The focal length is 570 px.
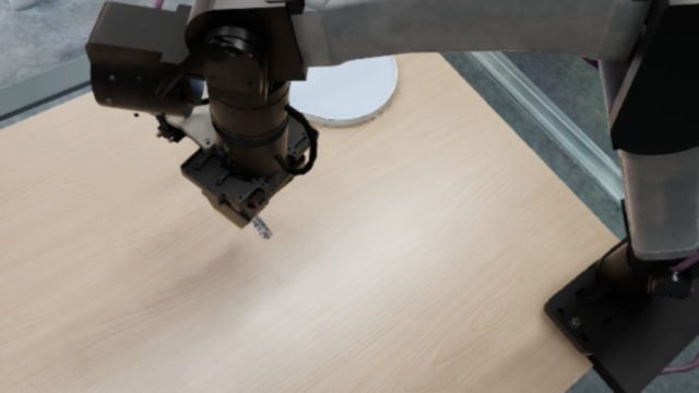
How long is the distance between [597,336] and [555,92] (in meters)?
1.153

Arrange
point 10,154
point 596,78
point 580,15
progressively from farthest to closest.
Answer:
point 596,78, point 10,154, point 580,15

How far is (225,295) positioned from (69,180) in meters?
0.224

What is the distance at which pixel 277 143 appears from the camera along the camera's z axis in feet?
1.408

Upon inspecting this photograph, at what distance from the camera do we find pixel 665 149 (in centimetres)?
34.9

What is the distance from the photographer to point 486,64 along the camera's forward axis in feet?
5.283

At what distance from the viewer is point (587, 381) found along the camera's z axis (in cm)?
123.4

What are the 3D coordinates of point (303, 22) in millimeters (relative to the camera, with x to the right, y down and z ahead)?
(-25, -93, 303)

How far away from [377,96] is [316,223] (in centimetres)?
19.6

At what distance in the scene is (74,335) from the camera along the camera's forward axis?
1.844 feet

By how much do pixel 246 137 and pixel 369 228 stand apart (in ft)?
0.932

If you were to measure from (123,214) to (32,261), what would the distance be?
3.96 inches

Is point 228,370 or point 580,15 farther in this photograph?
point 228,370

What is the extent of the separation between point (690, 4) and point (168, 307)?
0.515 meters

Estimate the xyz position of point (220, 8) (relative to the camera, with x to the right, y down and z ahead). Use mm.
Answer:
(-67, -98, 297)

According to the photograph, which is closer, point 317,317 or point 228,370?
point 228,370

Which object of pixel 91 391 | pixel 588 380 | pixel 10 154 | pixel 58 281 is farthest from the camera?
pixel 588 380

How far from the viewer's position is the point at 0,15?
1.500 m

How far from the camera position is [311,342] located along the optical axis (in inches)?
23.17

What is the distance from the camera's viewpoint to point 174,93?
0.374 m

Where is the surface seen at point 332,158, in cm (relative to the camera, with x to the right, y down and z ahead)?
(-2.1, -4.6, 69.8)

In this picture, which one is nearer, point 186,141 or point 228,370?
point 228,370

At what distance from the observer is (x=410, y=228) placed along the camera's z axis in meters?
0.666
